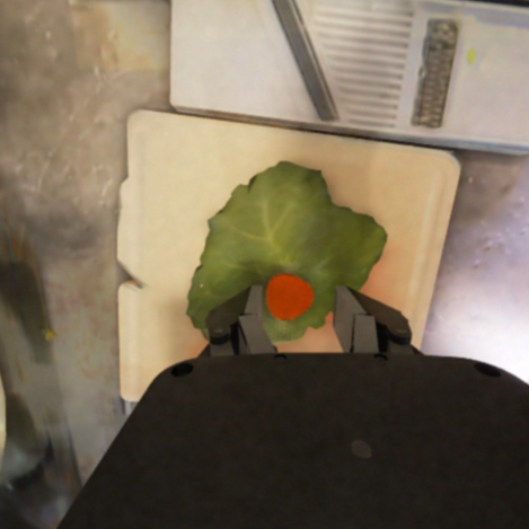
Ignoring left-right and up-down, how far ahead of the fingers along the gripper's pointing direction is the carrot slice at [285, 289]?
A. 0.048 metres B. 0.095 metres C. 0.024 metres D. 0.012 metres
D.
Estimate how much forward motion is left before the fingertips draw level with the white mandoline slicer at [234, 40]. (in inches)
1.0 inches
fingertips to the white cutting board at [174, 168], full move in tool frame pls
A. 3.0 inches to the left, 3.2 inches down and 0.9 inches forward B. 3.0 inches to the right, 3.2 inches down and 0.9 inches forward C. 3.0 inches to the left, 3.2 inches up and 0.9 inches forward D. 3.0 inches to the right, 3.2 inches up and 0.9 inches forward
C.
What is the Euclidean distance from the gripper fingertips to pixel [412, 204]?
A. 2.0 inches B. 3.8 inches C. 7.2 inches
B.
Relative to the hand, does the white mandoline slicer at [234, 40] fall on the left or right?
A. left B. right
A.
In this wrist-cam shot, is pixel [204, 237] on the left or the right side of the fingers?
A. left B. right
A.
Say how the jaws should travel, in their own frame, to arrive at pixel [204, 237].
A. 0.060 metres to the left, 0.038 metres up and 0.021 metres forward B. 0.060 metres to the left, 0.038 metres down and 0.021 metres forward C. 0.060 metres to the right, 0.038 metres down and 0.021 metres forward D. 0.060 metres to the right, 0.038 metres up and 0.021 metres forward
A.
